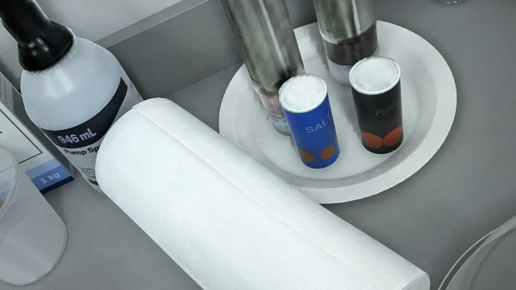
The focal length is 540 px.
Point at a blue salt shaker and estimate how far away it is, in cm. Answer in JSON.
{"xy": [321, 136], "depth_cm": 47.2}
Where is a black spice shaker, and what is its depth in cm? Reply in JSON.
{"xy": [379, 107], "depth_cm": 44.4}
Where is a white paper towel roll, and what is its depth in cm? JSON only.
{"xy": [269, 226], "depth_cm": 37.7}
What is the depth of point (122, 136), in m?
0.473
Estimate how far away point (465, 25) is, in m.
0.557
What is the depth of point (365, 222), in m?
0.468
